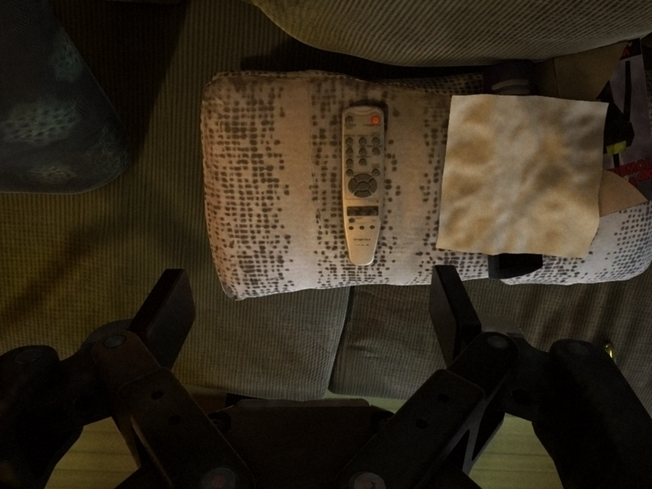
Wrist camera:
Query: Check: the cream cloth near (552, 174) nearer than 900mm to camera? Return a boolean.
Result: True
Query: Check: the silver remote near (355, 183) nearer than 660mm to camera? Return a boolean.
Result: True
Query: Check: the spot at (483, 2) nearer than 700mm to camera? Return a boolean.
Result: True
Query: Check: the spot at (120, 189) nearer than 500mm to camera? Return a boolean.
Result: False
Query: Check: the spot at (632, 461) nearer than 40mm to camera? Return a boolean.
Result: False
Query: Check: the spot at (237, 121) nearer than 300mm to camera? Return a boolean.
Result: False
